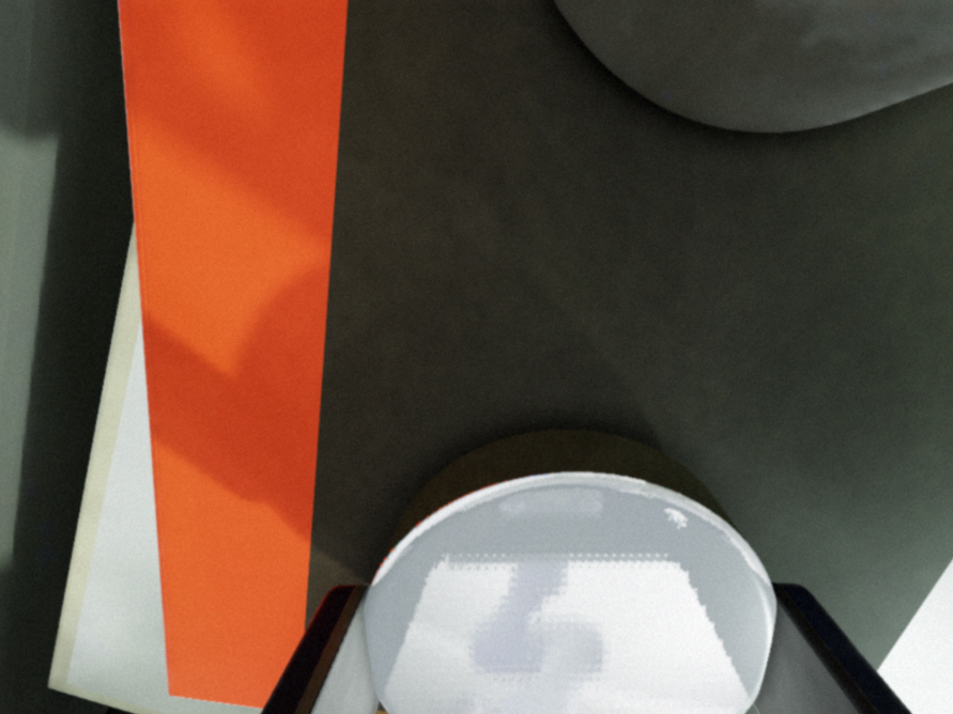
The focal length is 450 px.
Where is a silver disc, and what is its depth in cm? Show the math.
Location: (592, 677)
Endpoints: (380, 563), (767, 660)
Span in pixels = sqrt((767 - 380)**2 + (660 - 563)**2) = 399 px
Actual span ~ 5.9 cm
Distance = focal length * actual span / span in pixels = 450 * 5.9 / 399 = 6.7 cm
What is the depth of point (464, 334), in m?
0.07
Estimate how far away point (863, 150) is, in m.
0.07
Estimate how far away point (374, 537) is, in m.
0.09
